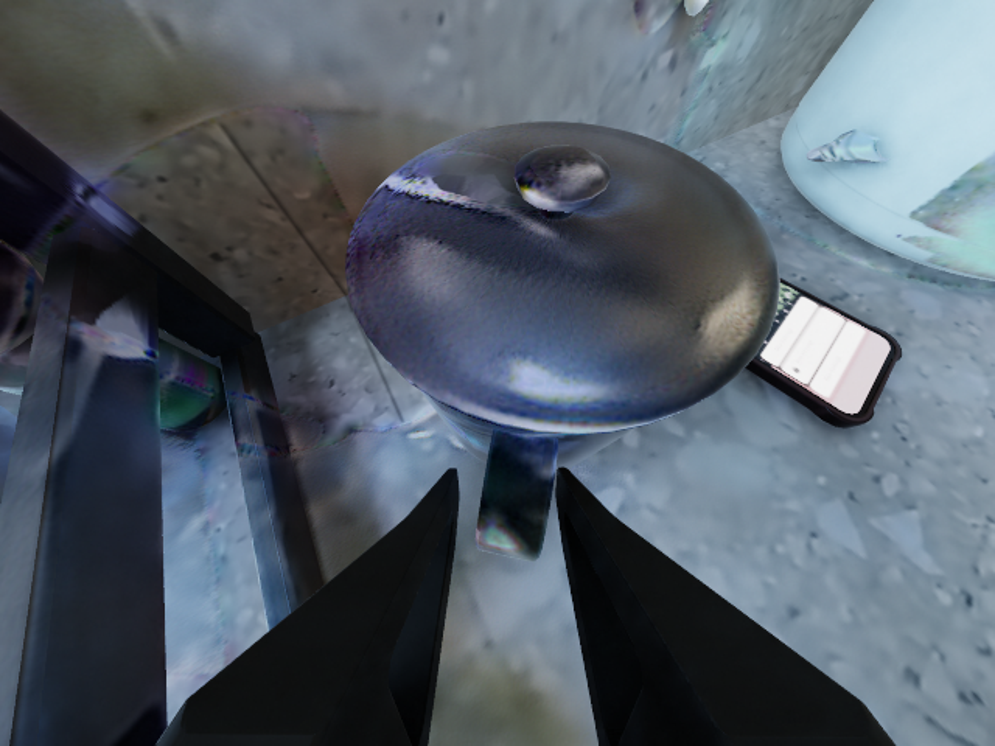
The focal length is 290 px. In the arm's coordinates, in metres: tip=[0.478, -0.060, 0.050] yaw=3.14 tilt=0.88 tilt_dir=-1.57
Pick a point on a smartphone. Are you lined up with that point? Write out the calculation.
Smartphone: at (848, 381)
Spot straight below the gripper: (506, 488)
Offset right in the picture ≈ 0.215 m
Offset up in the picture ≈ 0.061 m
Picture right, in the arm's axes = (cos(yaw), sin(yaw)) = (cos(3.14), sin(3.14)) = (-1.000, 0.002)
Picture up, in the arm's axes = (-sin(yaw), cos(yaw)) = (-0.002, -1.000)
Move = offset right · picture right + offset up · picture up = 0.215 · (-1.000, 0.002) + 0.061 · (-0.002, -1.000) = (-0.215, -0.061) m
New position = tip + move = (0.478, -0.060) + (-0.215, -0.061) = (0.263, -0.121) m
Distance to move = √((-0.215)² + (-0.061)²) = 0.223 m
Lined up (within 0.02 m)? 0.223 ≥ 0.02, so no
